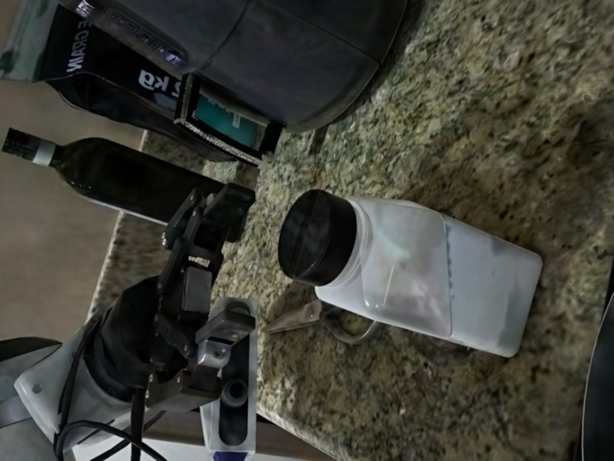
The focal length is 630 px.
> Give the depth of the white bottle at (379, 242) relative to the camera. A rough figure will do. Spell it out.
thirty-six centimetres
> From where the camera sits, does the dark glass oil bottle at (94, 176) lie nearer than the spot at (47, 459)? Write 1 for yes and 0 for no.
0
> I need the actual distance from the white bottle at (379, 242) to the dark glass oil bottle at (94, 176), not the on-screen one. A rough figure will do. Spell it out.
forty-nine centimetres
